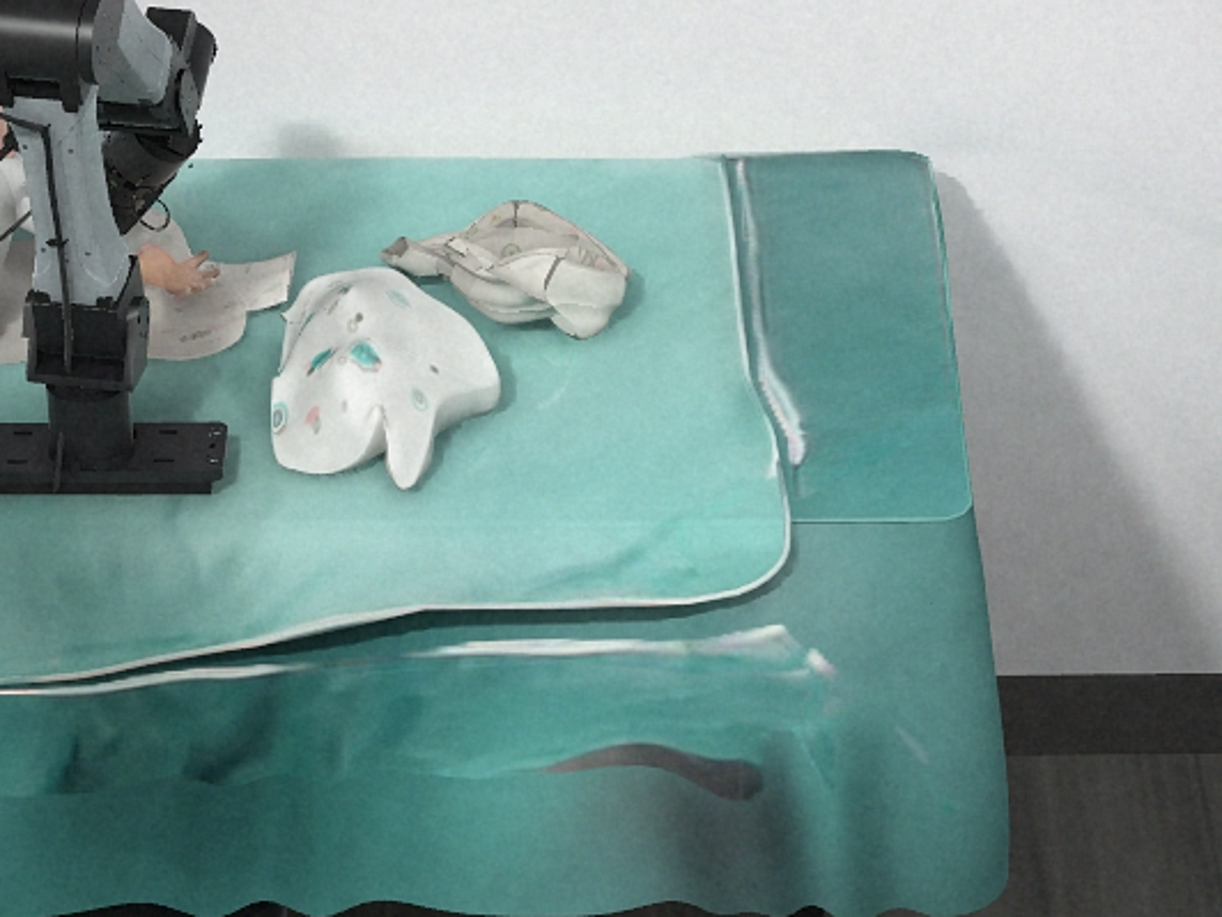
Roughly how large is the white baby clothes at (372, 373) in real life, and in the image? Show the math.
Actual size ≈ 17.2 cm
Opposite edges: (280, 358), (500, 396)
Size in the image = √((500 − 280)² + (396 − 358)²) = 223 px
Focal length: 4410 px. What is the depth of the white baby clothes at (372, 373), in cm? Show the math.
Distance = focal length × actual size ÷ size in the image = 4410 × 17.2 ÷ 223 = 340.1 cm
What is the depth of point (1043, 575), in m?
4.076
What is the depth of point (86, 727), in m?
3.279
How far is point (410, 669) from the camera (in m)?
3.296
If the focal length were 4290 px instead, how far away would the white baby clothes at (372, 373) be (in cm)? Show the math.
Distance = focal length × actual size ÷ size in the image = 4290 × 17.2 ÷ 223 = 330.9 cm
